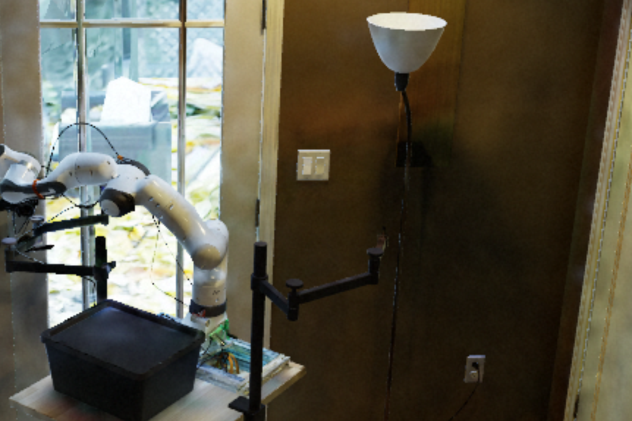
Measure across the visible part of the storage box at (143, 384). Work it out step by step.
Physical size ≈ 43.2 cm
Endpoints: (53, 383), (193, 385)
Size in pixels = √((193 − 53)² + (385 − 383)²) = 140 px
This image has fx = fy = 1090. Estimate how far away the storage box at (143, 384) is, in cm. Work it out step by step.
Distance from the camera = focal length × physical size ÷ size in pixels = 1090 × 43.2 ÷ 140 = 336.3 cm
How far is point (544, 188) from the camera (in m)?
4.023
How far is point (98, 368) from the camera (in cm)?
320.6
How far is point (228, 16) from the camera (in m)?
3.769
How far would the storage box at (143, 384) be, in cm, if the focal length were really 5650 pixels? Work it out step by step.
Distance from the camera = focal length × physical size ÷ size in pixels = 5650 × 43.2 ÷ 140 = 1743.4 cm
